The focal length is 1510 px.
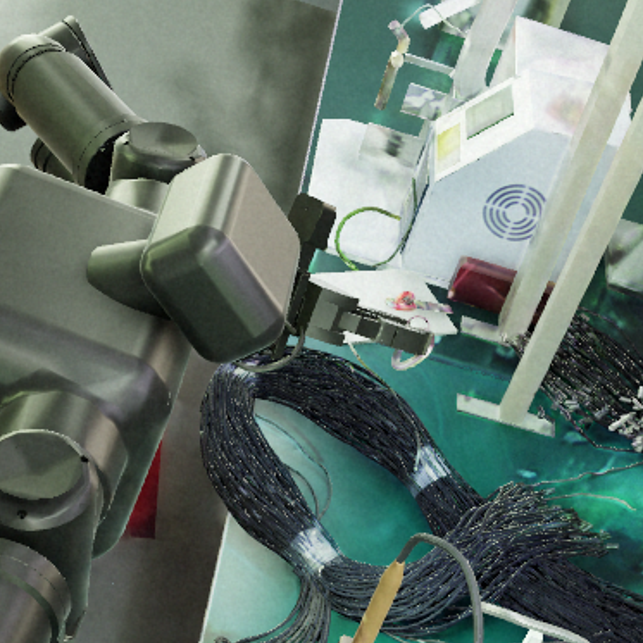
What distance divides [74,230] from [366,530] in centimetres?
67.2

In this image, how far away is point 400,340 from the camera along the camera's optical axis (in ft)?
5.383

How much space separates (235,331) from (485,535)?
66.6 centimetres

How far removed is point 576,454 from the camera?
6.500 ft

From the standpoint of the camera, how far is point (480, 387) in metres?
2.038

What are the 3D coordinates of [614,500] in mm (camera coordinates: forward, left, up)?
(1927, -376, -230)

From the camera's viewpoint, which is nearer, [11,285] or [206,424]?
[11,285]

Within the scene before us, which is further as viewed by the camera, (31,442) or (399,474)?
(399,474)

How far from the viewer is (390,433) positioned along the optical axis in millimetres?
1825

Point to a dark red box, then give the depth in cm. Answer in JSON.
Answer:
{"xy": [476, 273], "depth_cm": 214.1}

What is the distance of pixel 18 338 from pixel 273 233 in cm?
20.9

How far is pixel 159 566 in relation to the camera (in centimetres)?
268.0

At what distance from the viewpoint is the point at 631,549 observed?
6.111 ft

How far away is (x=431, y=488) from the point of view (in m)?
1.784

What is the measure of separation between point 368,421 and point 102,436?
77.9 centimetres

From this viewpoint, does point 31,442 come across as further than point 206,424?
No

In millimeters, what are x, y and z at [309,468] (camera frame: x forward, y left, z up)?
(1818, 15, -177)

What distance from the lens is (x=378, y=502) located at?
71.01 inches
